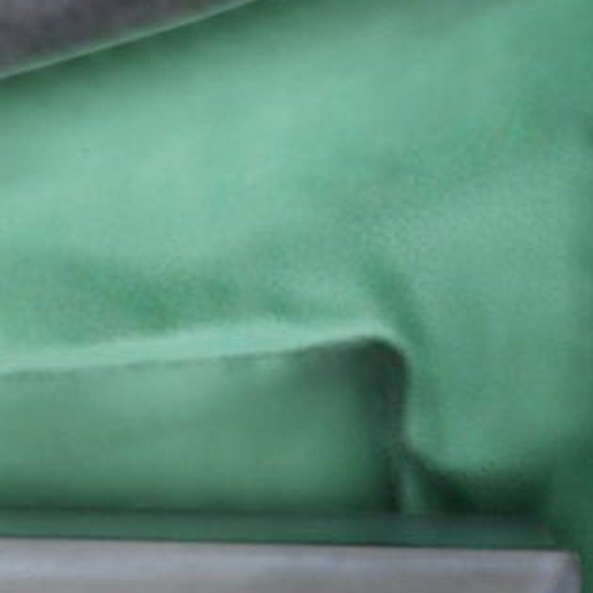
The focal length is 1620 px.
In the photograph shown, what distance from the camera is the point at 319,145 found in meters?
0.234

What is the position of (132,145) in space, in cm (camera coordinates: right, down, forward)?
(-2.4, -2.2, 23.7)

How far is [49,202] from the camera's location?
0.782 feet

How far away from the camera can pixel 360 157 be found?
0.234 m

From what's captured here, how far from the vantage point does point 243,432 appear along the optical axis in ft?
0.781

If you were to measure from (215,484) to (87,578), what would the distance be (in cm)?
3.9

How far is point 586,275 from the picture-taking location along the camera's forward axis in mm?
231

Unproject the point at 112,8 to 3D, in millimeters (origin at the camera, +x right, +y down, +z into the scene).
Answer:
(-22, -34, 191)

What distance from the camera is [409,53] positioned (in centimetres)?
23.2

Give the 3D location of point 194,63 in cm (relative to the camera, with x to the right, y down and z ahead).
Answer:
(-1.5, -3.4, 23.5)

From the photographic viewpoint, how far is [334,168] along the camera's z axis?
9.22 inches

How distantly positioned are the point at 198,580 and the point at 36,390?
51 mm

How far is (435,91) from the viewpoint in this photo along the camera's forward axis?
232 millimetres

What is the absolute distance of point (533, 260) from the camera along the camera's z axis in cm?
23.2
